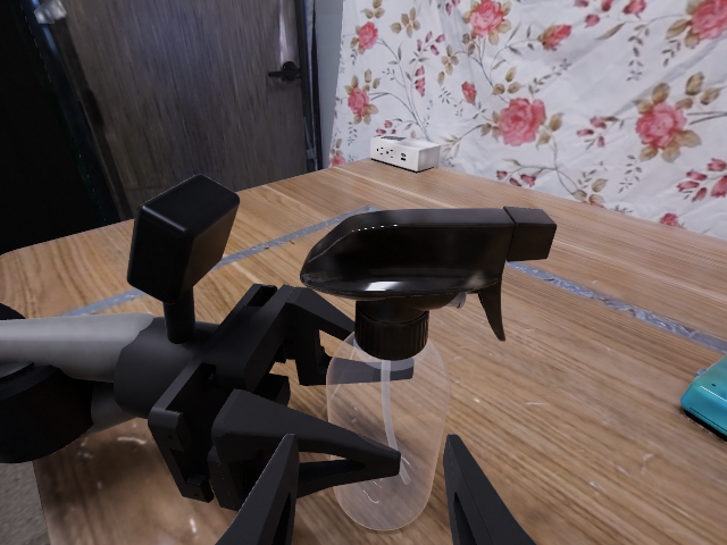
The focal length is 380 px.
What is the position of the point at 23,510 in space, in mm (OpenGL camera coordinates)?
(-939, -657, -1049)

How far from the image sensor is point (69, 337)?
7.41 inches

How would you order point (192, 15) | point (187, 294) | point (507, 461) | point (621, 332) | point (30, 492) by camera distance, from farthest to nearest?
point (192, 15) > point (30, 492) > point (621, 332) > point (507, 461) > point (187, 294)

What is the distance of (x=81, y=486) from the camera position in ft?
0.782

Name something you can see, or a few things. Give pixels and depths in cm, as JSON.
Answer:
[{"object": "black spray nozzle", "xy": [397, 305], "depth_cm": 14.1}, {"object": "white power socket box", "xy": [419, 152], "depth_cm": 75.0}]

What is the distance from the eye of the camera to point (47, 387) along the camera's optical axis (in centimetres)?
18.3

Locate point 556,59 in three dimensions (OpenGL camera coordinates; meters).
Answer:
(0.305, 0.338, -0.603)

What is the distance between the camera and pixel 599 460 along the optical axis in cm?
25.2

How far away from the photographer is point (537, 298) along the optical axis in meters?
0.407

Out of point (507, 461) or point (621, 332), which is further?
point (621, 332)

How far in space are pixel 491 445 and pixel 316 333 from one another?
5.78 inches

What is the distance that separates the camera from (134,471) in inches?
9.69

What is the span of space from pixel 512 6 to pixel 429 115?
0.798ft

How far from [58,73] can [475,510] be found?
1.806 meters

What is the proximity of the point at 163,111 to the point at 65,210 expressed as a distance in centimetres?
55.2

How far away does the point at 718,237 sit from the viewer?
1.743ft

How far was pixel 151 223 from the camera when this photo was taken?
0.448ft

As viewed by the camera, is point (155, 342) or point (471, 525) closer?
point (471, 525)
